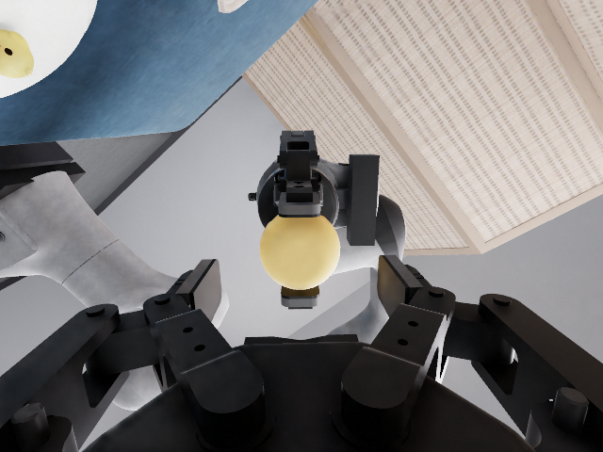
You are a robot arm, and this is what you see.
Q: How far is the surface at (x=354, y=187) in front of your fingers, counting only the gripper's forward direction? Roughly is fine. Tell me briefly.
A: It's 16 cm.
Q: If the end effector travels 50 cm straight along where it's pointed, does it stop short of the surface at (x=42, y=86)?
A: nope
Q: Fingertips to the surface at (x=285, y=153): how far? Roughly is fine. Tell me briefly.
A: Something like 8 cm.
Q: Given the wrist camera frame, should the end effector be moved up or down to point directly at the surface at (x=42, y=86)? Tell me briefly.
A: Go up.
Q: Q: in the gripper frame, how should the end effector translate to align with the surface at (x=354, y=187)? Roughly is fine. Tell me briefly.
A: Shift 6 cm right and 2 cm up.
Q: Looking at the image, is the surface at (x=42, y=86) situated on the gripper's left or right? Tell me briefly.
A: Pretty sure it's left.
Q: How far from the camera would you say the yellow hollow dome near (x=294, y=257) is? Roughly is fine. Tell me briefly.
A: About 17 cm from the camera.
